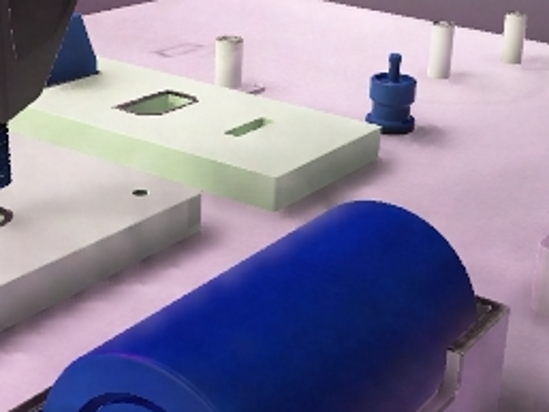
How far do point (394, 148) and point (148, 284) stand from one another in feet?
0.33

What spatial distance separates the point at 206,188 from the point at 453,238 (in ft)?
0.20

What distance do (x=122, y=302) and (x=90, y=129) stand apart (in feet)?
0.26

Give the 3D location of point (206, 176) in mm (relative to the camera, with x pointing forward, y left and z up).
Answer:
(250, 16, 7)

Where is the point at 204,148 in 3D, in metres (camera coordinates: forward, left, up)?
(0.254, 0.017, 0.014)

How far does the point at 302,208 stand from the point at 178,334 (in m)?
0.12

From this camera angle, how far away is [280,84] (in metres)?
0.34

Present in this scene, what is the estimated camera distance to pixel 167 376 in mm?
117

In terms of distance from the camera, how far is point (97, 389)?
0.12m

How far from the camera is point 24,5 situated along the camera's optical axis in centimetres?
19.2

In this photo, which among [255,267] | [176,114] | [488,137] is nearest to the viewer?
[255,267]

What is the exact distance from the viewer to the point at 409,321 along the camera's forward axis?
0.14 meters

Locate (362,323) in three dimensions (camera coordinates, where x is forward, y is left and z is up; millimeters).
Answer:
(136, -11, -15)

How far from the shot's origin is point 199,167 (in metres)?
0.25

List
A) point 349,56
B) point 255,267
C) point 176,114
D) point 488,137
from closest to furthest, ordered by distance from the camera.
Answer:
point 255,267 → point 176,114 → point 488,137 → point 349,56

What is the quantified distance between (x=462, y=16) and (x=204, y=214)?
278 mm

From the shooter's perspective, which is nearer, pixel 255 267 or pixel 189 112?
pixel 255 267

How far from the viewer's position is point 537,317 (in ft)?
0.66

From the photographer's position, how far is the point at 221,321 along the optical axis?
12.7cm

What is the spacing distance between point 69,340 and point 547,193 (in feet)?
0.42

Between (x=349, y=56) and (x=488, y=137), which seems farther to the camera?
(x=349, y=56)

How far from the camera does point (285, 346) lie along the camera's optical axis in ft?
0.41
